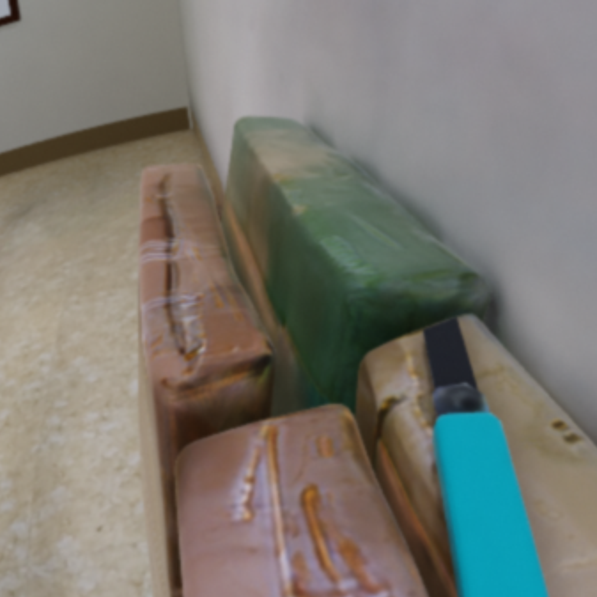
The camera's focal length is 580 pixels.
> I'd like the distance from the camera to the spot at (238, 539).
A: 5.3 centimetres
B: 17.4 centimetres
C: 7.9 centimetres
D: 11.7 centimetres
B: 17.4 centimetres
> the spot at (349, 479) further from lens than the spot at (333, 362)
A: No
B: Yes
A: No
> what is distance of the spot at (353, 302) to the camera
A: 28.5 centimetres
B: 43.1 centimetres
A: 28.5 centimetres
> The spot at (238, 539) is how far from the spot at (333, 362)?
A: 7.1 centimetres
B: 27.9 centimetres
C: 14.1 centimetres
D: 55.2 centimetres
C: 14.1 centimetres
> Please identify which of the spot at (186, 266) and the spot at (339, 280) is nearest the camera.
A: the spot at (186, 266)
B: the spot at (339, 280)
B: the spot at (339, 280)
> Distance, the spot at (349, 479) to the spot at (186, 266)?
A: 22.5 centimetres
B: 33.7 centimetres
C: 15.0 centimetres
A: 22.5 centimetres
> What's the camera's distance to the spot at (153, 371)?
A: 17.8 centimetres
B: 28.5 centimetres
B: 28.5 centimetres
